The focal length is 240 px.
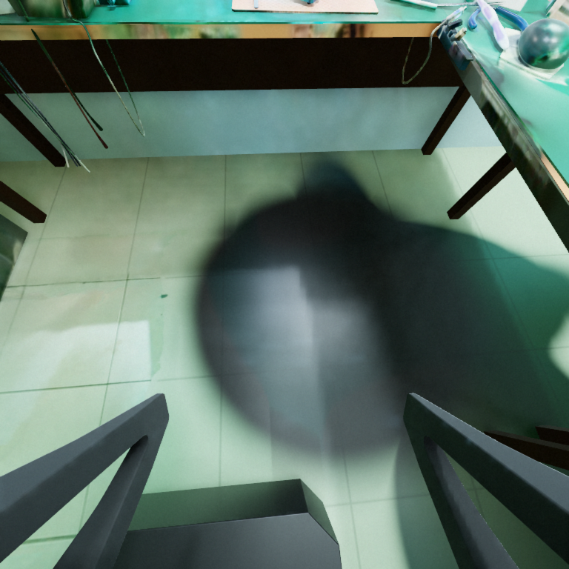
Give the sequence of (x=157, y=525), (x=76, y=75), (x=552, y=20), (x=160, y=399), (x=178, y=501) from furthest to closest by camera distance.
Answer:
(x=76, y=75) > (x=178, y=501) > (x=157, y=525) > (x=552, y=20) > (x=160, y=399)

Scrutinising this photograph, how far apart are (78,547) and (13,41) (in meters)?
1.455

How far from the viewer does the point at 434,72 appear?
1.002m

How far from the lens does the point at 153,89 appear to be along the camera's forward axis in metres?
0.979

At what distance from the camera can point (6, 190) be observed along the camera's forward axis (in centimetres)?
95.3

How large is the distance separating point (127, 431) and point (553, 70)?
66.2cm

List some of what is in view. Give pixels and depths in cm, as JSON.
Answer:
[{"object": "white cable", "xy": [452, 17], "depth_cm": 40.3}, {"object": "blue pliers", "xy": [507, 14], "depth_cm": 42.1}, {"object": "white paper", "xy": [513, 55], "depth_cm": 38.1}, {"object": "purple toothbrush", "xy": [503, 36], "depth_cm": 38.4}]

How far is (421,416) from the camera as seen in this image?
88 mm

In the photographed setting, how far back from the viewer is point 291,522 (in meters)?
0.536

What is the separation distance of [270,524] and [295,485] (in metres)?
0.173

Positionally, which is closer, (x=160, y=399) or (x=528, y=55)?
(x=160, y=399)

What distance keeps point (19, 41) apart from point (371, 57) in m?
1.247

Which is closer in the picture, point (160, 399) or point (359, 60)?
point (160, 399)

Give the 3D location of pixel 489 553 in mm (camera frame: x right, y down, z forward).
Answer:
(56, 74, 66)

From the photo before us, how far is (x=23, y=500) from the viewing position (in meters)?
0.048

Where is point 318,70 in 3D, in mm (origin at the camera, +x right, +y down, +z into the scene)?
(138, -858, 963)

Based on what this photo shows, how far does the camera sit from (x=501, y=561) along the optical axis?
65 mm

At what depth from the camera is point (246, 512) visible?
0.564 m
